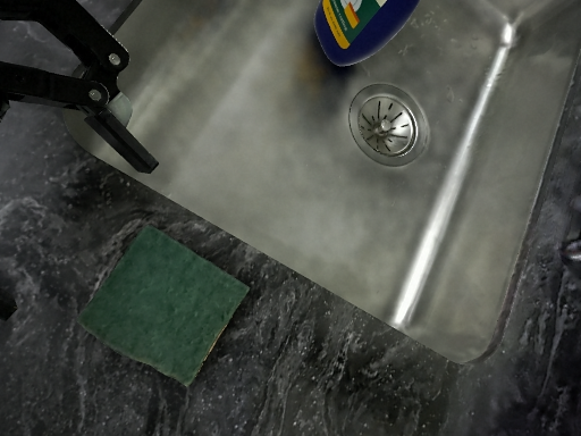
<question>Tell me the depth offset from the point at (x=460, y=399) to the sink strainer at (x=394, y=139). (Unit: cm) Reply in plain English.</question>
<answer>The gap is 22.9cm.</answer>
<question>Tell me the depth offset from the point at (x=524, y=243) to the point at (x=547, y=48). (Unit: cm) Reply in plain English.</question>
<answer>The gap is 15.1cm.</answer>
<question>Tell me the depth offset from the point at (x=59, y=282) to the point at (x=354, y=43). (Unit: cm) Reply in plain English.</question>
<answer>The gap is 21.1cm.</answer>
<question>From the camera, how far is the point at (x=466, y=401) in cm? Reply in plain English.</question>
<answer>32.1cm or so.</answer>
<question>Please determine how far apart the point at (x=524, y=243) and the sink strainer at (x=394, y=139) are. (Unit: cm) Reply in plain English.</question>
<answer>Close to 22.9cm.</answer>
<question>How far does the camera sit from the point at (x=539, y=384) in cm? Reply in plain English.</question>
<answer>Roughly 34.6cm from the viewpoint.</answer>
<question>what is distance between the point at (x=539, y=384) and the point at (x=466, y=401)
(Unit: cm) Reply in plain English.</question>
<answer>roughly 7.8cm</answer>
